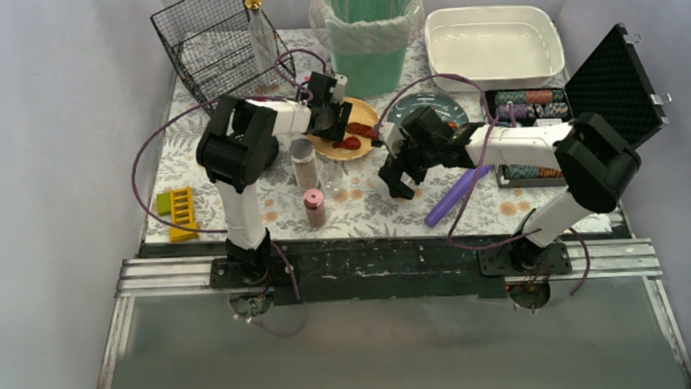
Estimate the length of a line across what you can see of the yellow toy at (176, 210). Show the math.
Physical span ~ 8.6 cm
Opposite edges: (158, 214), (193, 207)
Span in pixels = sqrt((193 - 158)**2 + (214 - 207)**2) = 36 px
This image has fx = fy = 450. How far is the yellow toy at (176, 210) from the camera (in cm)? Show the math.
Depth = focal length * physical span / span in pixels = 450 * 8.6 / 36 = 107.5 cm
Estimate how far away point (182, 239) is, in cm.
104.6
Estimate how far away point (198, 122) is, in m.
1.226
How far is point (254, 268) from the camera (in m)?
0.935
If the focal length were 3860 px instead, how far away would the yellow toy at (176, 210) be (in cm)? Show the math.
Depth = focal length * physical span / span in pixels = 3860 * 8.6 / 36 = 922.1 cm
